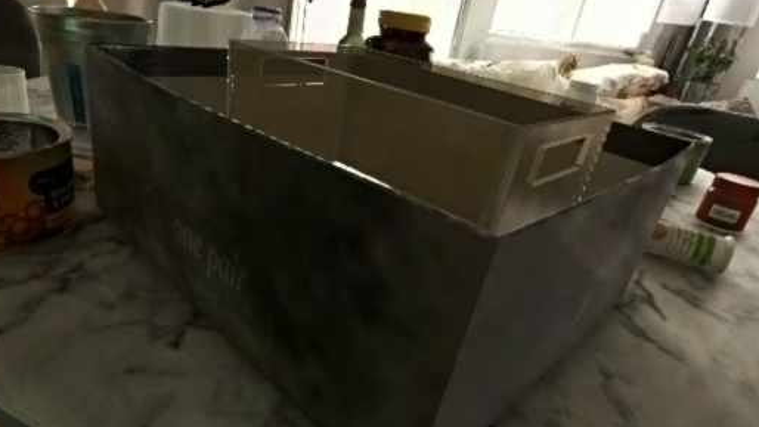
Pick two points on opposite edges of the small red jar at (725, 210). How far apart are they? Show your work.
Physical size ≈ 3.8 cm
Opposite edges: (719, 230), (730, 195)
Apparent size = √((730 - 719)² + (230 - 195)²) = 37 px
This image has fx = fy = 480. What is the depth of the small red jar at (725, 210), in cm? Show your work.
Depth = focal length × physical size / apparent size = 480 × 3.8 / 37 = 49.3 cm
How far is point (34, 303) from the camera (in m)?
0.255
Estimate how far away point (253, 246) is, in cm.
21.1
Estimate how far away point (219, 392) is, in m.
0.219
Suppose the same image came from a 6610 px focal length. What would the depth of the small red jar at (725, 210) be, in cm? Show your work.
Depth = focal length × physical size / apparent size = 6610 × 3.8 / 37 = 678.9 cm
